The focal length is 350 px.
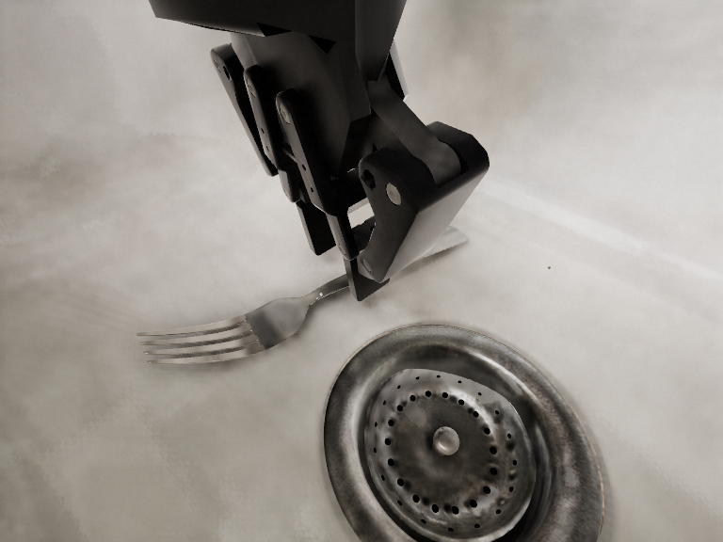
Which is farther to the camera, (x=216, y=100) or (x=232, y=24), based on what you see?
(x=216, y=100)

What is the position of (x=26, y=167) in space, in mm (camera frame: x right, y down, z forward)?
(-184, -57, 194)

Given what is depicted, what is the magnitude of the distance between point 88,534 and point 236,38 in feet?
0.576

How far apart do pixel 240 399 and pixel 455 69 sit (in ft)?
0.827

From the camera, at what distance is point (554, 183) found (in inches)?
9.61

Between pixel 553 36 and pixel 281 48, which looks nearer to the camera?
pixel 281 48

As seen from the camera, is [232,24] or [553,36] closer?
[232,24]

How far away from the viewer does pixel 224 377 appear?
15.9cm

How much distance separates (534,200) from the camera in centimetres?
25.2

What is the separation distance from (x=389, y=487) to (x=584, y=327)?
0.445 ft

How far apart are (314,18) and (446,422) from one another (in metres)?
0.185

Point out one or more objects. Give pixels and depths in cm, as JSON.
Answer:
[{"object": "sink drain strainer", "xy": [425, 466], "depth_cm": 17.4}, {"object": "fork", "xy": [264, 322], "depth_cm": 18.0}]

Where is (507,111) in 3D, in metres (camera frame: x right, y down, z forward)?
(0.101, -0.110, 0.242)

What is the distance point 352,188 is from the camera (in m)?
0.130

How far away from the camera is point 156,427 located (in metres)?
0.141

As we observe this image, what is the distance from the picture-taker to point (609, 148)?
0.711ft

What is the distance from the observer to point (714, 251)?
0.677 ft

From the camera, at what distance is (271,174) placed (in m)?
0.179
